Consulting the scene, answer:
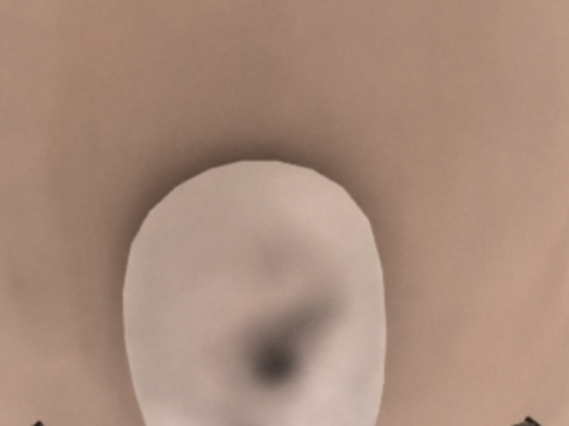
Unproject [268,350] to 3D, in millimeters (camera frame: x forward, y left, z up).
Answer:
(62, 3, -23)

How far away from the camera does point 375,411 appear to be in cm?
7.9

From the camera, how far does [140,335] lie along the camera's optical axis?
63mm

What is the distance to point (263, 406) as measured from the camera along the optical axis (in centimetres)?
6.5

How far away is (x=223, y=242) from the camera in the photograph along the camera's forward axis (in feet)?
0.203

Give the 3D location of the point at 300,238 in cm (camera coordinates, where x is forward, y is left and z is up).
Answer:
(6.4, -0.3, -0.4)

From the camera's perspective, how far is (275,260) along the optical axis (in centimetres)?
6.2

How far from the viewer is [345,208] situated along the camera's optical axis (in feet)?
0.238

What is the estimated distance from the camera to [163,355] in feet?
0.199

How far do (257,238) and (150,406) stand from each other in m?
0.041

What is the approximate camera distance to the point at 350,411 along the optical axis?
2.84 inches

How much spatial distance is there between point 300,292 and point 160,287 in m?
0.024

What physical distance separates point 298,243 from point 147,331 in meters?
0.031

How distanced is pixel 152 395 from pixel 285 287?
0.112 feet

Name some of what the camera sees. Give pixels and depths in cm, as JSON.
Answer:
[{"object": "white computer mouse", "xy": [288, 253], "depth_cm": 6.3}]
